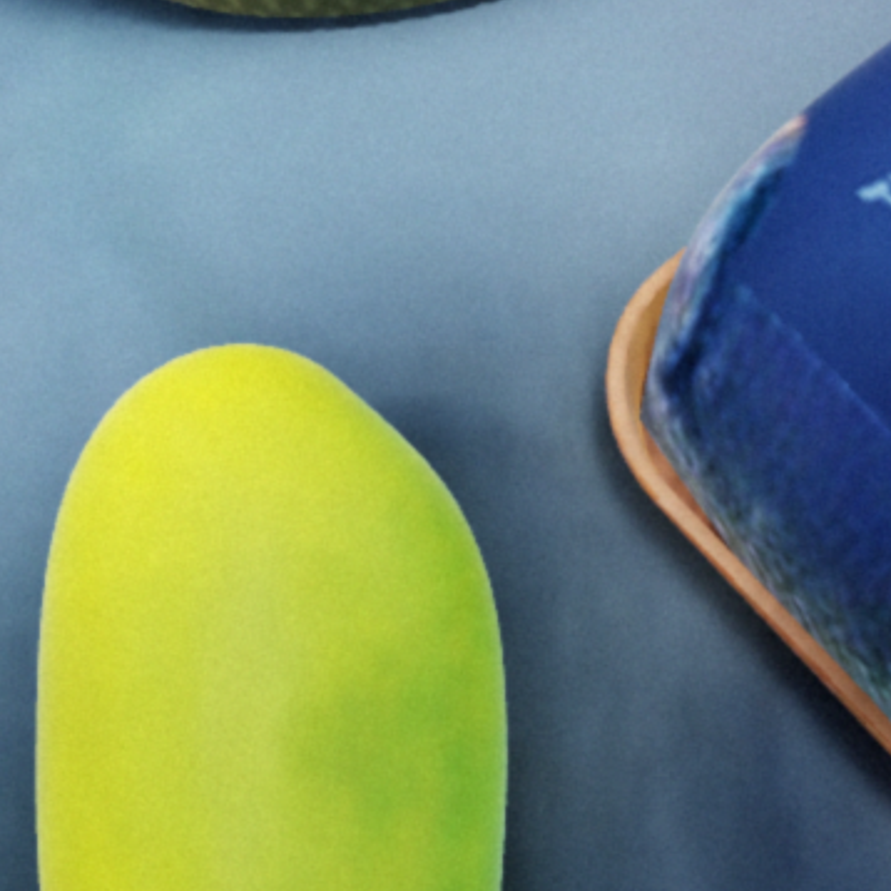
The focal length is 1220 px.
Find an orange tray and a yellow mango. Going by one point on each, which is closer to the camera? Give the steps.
Orange tray: at (640, 324), depth ≈ 20.3 cm
Yellow mango: at (267, 593), depth ≈ 14.5 cm
Depths: 14.5 < 20.3
Closer: yellow mango
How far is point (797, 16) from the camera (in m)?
0.246
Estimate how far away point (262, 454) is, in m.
0.155
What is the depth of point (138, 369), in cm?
22.4
